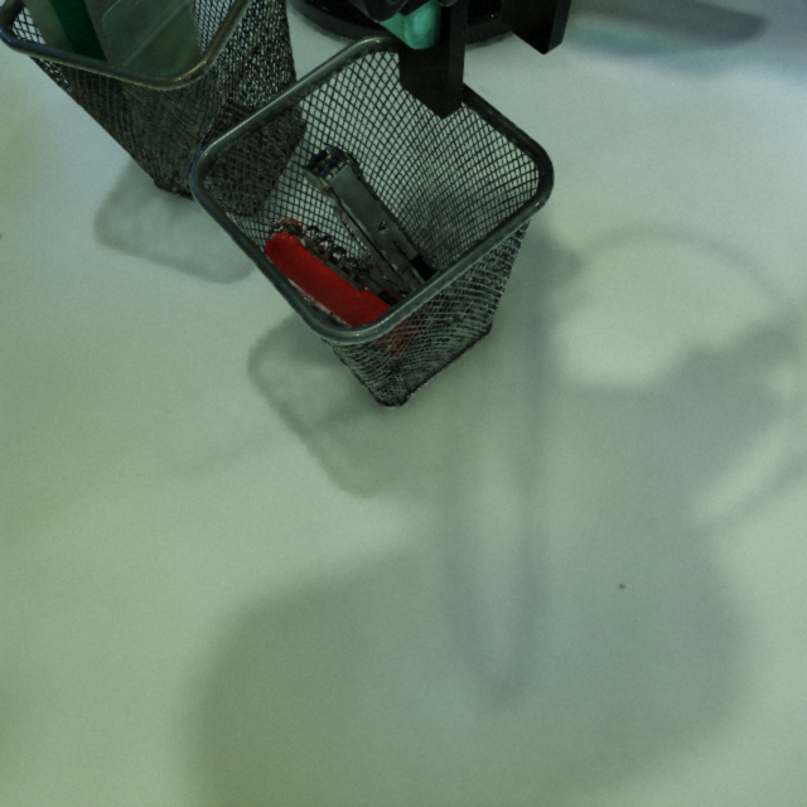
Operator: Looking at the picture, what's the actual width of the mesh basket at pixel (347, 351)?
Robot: Looks like 0.098 m.
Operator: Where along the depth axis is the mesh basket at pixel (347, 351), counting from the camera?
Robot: Maybe 0.227 m.
